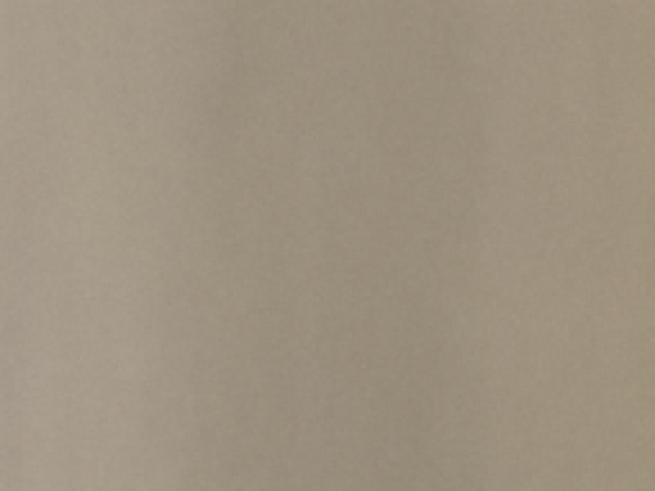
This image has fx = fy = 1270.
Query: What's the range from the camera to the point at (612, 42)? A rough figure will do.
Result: 5 cm.
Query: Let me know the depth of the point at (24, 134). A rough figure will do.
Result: 5 cm.
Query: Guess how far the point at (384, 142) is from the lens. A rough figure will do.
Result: 4 cm.
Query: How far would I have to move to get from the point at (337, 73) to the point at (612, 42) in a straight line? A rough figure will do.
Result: 1 cm.
